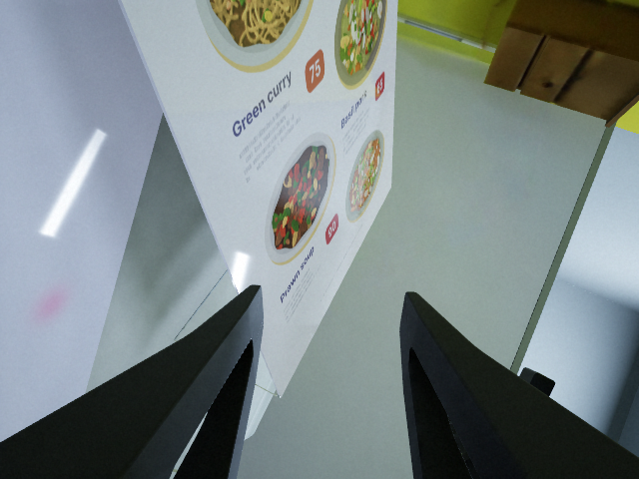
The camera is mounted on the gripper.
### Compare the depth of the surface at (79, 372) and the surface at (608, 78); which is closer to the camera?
The surface at (79, 372).

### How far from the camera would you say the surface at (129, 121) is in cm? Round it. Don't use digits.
Fifteen centimetres.

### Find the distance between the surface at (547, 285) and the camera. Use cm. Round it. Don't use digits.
One hundred fifteen centimetres.

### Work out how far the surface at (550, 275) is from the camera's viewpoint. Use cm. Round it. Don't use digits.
One hundred fifteen centimetres.

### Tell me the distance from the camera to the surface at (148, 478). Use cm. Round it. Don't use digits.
Five centimetres.

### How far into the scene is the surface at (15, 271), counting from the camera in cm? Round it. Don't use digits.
Thirteen centimetres.

